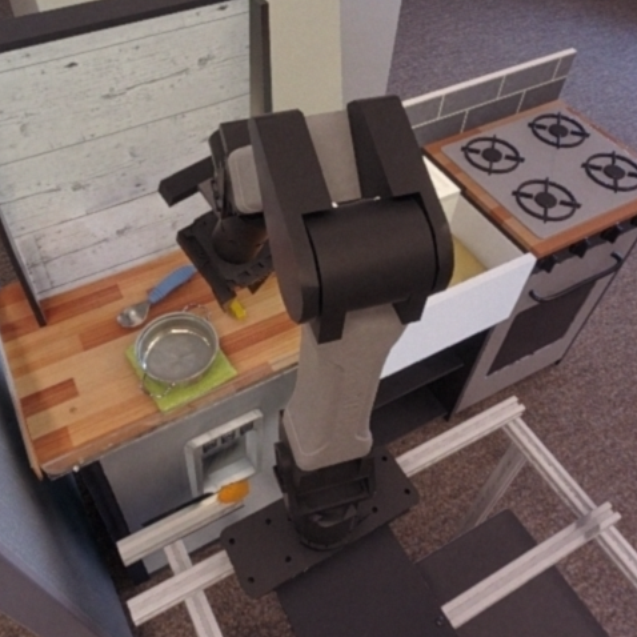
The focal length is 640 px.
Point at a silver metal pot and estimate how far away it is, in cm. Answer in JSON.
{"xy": [171, 359], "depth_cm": 78.2}
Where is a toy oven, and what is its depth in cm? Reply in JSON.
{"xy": [568, 303], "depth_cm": 118.2}
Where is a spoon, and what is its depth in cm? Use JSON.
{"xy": [163, 288], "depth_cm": 84.9}
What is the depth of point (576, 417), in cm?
132.9
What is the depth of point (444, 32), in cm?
239.7
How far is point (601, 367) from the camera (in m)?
1.413
